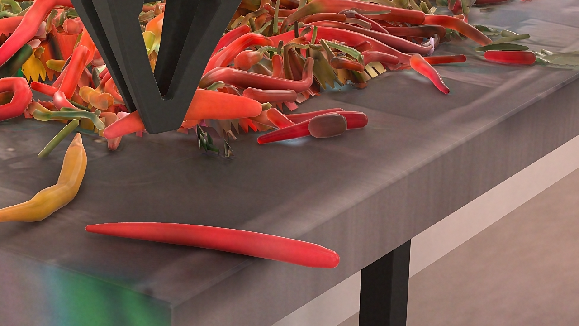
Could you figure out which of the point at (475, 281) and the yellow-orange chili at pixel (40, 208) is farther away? point at (475, 281)
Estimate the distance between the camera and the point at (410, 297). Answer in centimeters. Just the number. 241.2
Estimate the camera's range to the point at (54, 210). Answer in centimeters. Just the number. 79.4
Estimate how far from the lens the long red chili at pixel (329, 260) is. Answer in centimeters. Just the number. 74.2
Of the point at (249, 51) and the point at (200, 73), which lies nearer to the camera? point at (200, 73)
